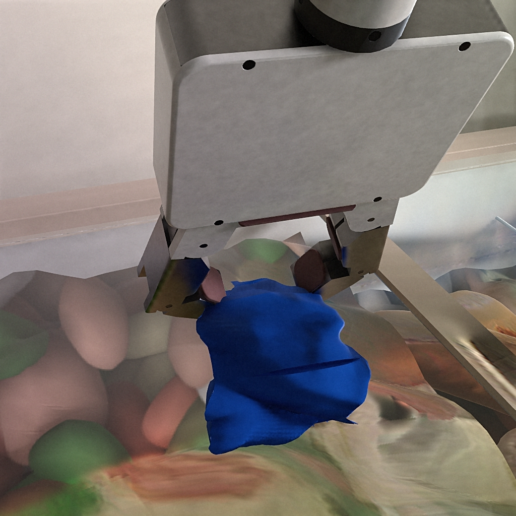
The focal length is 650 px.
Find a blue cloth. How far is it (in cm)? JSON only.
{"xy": [283, 363], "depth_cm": 44.3}
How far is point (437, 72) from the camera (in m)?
0.288
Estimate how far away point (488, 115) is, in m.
1.217
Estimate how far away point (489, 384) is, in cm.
61.9
